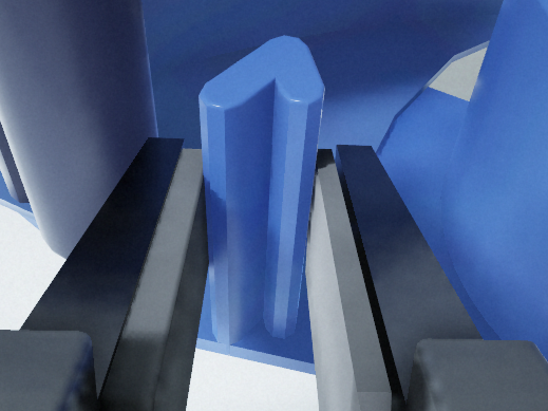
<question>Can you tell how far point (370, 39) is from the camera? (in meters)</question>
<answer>0.136 meters.</answer>
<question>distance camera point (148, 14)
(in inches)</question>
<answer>Depth: 4.6 inches.</answer>
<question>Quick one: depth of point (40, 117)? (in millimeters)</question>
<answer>76 millimeters from the camera.</answer>
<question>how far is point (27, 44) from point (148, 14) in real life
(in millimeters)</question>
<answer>Looks like 51 millimeters.</answer>
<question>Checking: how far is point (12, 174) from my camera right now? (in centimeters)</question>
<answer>9.9 centimeters or so.</answer>
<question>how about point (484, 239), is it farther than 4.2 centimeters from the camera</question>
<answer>yes</answer>
